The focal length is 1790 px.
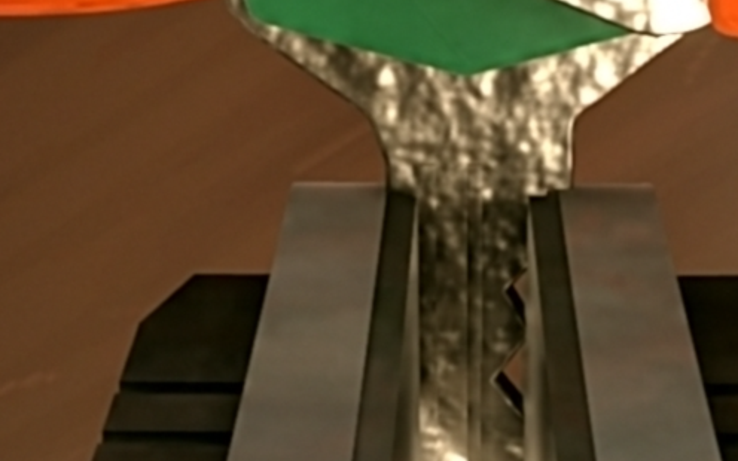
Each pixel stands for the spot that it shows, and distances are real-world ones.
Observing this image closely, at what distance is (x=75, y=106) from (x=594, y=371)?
172mm

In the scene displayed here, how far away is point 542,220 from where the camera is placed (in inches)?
3.53

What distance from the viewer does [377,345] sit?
8.0cm

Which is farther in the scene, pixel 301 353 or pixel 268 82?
pixel 268 82

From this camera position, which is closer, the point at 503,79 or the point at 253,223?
the point at 503,79

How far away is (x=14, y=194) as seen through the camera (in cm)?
24.7

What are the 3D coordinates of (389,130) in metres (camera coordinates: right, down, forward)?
(0.001, -0.005, 0.091)

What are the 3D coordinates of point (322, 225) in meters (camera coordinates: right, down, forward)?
(-0.002, 0.000, 0.090)

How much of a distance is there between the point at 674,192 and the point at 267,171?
0.05 metres

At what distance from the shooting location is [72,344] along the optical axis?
0.833 ft

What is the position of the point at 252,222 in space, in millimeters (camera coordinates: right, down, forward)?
(-16, -1, 242)

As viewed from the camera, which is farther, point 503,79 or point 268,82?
point 268,82

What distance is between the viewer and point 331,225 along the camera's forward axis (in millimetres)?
90

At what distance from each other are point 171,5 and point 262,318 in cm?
15.6

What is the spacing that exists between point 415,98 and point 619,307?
0.052ft

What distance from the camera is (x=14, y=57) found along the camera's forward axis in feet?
0.78

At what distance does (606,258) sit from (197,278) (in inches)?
0.85

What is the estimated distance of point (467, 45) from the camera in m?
0.09

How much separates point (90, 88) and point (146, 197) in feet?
0.05

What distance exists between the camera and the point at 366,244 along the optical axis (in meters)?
0.09

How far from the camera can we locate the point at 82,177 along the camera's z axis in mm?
244
